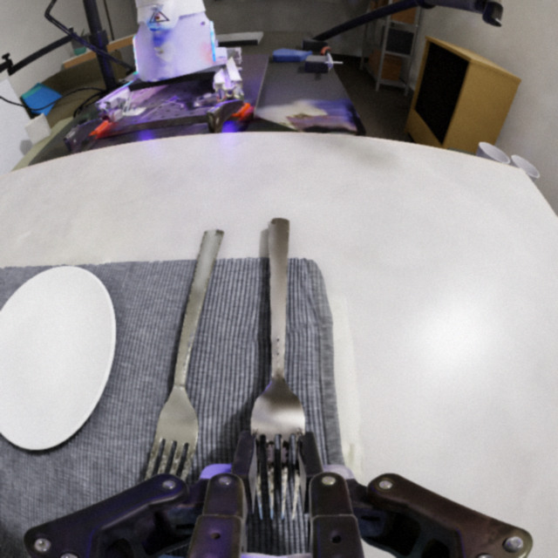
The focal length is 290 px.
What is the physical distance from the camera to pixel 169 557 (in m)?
0.080

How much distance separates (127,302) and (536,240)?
1.294 ft

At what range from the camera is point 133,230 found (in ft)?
0.741

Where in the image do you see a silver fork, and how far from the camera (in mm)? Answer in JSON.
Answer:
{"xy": [178, 411], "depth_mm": 140}

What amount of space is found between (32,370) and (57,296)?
6.1 cm

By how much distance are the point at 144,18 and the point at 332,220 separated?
0.448m

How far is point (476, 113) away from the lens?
109.5 centimetres

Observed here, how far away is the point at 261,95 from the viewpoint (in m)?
0.445

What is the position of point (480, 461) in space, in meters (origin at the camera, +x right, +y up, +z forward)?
(0.124, -0.112, 0.121)

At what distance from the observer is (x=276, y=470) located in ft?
0.418

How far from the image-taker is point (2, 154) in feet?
3.196

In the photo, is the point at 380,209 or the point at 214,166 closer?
the point at 380,209

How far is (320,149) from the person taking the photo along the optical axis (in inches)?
11.53

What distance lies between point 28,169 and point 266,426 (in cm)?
51.0

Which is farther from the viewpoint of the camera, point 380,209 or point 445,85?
point 445,85

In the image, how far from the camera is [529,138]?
93.0 cm

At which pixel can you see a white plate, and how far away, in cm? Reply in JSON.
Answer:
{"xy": [77, 321], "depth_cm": 16.7}

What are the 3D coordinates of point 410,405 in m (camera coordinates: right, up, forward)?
(0.077, -0.075, 0.146)

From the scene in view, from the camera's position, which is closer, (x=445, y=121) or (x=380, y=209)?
(x=380, y=209)
